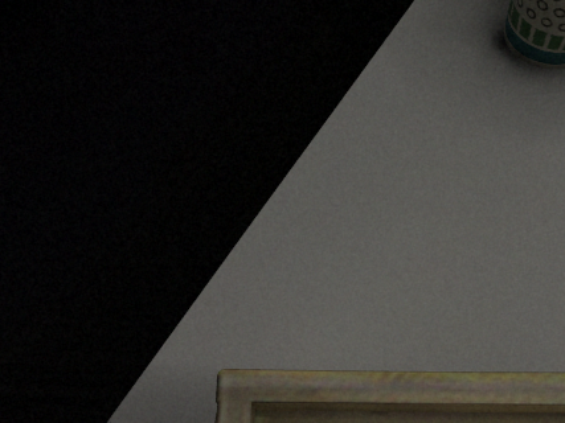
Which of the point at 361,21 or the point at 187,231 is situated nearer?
the point at 187,231

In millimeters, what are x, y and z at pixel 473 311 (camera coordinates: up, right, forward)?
(-53, 101, 331)

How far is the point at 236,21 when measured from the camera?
145.3 centimetres

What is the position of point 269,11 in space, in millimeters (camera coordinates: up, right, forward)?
(469, -31, 1464)

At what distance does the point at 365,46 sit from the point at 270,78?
0.750 feet

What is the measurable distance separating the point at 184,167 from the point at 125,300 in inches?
11.67

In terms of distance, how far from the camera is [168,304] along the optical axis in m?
1.128

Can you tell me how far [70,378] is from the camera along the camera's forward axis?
1073 millimetres

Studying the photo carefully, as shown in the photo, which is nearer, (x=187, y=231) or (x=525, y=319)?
(x=525, y=319)

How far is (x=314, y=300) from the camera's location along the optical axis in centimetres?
33.9

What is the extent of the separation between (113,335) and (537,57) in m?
0.903

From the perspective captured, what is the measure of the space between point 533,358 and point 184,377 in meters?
0.179

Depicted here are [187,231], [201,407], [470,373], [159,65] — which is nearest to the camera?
[470,373]

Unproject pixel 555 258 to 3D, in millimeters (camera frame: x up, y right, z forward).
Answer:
(-26, 151, 343)

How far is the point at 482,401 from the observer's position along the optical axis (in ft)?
0.566

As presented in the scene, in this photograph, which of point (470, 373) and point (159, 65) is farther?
point (159, 65)

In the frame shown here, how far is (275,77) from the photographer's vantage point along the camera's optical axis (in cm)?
136.8

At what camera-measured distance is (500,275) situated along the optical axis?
1.116ft

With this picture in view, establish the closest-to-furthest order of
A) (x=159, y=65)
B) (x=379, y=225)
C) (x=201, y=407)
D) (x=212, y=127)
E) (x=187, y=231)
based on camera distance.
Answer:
(x=201, y=407) → (x=379, y=225) → (x=187, y=231) → (x=212, y=127) → (x=159, y=65)

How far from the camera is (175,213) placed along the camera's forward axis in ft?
3.993

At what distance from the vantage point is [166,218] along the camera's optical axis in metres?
1.213

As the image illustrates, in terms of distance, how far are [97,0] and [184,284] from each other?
0.783 meters

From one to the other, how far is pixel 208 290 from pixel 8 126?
3.789 ft
